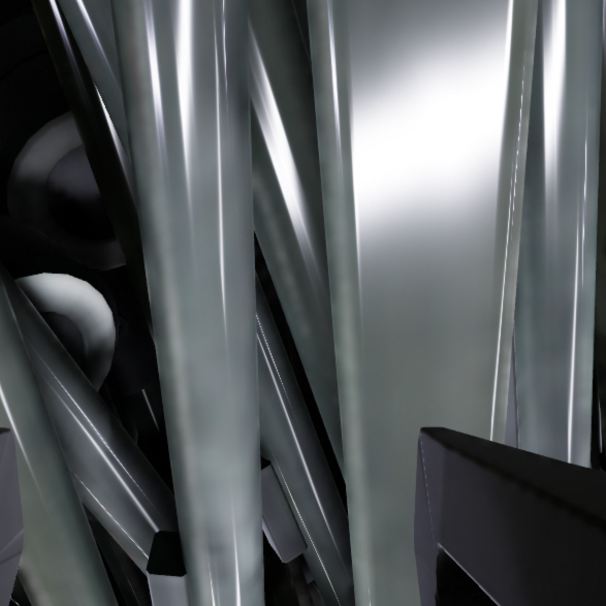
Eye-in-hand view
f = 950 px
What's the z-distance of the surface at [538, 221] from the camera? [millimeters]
163mm

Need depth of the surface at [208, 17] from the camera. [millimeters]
114mm

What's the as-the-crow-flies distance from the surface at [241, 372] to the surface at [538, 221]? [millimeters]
57mm

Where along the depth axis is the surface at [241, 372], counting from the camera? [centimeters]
15.8cm

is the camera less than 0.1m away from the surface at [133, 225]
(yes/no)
no

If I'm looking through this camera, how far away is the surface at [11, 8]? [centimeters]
38.3cm

